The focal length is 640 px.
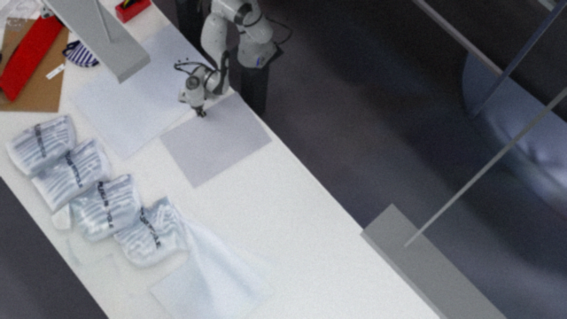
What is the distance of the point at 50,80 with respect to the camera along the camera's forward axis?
3.35 meters

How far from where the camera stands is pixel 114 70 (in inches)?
74.65

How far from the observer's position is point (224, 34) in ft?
9.36

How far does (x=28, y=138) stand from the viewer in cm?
316.0

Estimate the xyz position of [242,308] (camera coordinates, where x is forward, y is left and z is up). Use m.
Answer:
(2.982, 0.193, -0.699)

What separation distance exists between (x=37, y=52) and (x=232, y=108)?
3.528 feet

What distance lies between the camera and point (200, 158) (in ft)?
10.65

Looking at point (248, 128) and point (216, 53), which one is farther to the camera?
point (248, 128)

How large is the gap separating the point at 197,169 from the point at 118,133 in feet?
1.48

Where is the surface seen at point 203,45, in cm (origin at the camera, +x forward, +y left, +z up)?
(289.5, 36.4, 51.7)

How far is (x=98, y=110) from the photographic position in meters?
3.31

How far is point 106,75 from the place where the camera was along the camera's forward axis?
3.38m

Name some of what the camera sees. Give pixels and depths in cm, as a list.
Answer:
- bagged striped pouch (85,159): 312.2 cm
- brown cardboard sheet (28,100): 330.2 cm

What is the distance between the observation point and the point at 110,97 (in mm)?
3338

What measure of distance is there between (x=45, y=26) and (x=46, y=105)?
1.457 ft

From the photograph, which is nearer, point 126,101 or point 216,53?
point 216,53

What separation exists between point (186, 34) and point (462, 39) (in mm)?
1705

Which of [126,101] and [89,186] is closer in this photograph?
[89,186]
